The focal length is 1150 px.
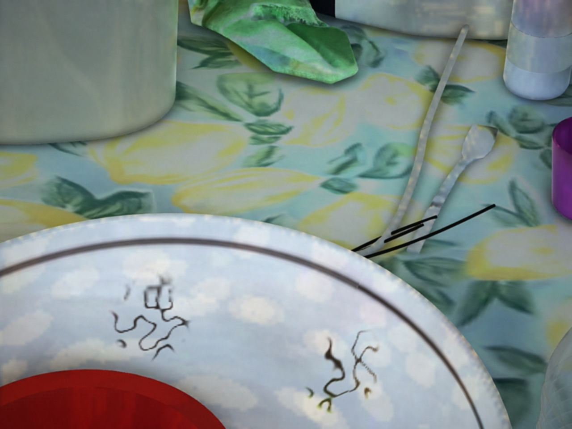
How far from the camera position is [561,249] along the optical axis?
71.0cm

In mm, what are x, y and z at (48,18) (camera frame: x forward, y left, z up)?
(729, 151, 124)

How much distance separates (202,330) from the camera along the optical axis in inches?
24.36

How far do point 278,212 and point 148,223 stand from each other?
0.460 ft

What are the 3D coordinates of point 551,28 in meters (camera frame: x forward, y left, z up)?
(0.805, -0.187, 0.131)

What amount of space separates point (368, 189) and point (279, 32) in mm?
190

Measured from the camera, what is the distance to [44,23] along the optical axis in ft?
2.397

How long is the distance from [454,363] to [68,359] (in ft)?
0.680

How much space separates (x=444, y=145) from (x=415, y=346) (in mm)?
266

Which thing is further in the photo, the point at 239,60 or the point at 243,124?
the point at 239,60

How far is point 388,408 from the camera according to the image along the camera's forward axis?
1.857ft

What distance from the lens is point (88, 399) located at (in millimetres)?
548

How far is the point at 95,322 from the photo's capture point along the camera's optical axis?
61.9 cm

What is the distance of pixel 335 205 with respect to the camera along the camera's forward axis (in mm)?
748

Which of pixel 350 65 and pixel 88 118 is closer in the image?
pixel 88 118

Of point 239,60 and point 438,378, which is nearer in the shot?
point 438,378

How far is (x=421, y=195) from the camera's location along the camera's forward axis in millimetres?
755
